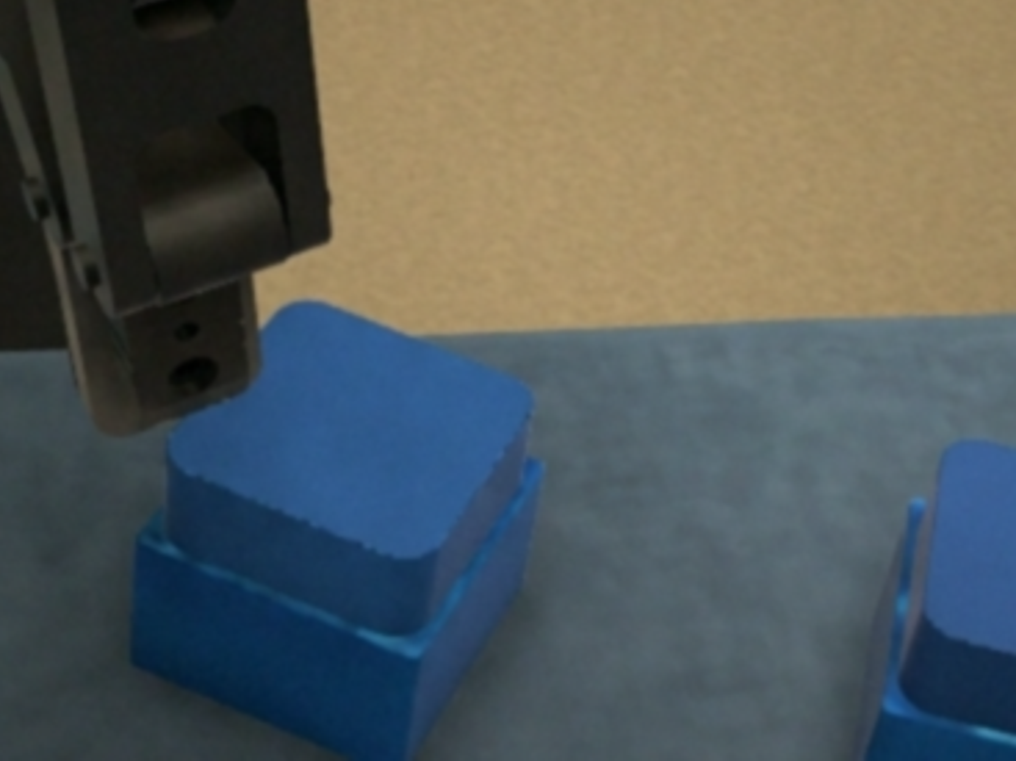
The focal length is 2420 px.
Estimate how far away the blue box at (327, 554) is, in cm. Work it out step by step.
Actual span ~ 8.5 cm
Edge pixels: (261, 722), (414, 338)
Span in pixels = sqrt((414 - 261)**2 + (722 - 338)**2) = 413 px
Depth = focal length * actual span / span in pixels = 2420 * 8.5 / 413 = 49.8 cm
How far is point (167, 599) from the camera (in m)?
0.490
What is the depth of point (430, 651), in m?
0.479
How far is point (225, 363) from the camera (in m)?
0.288
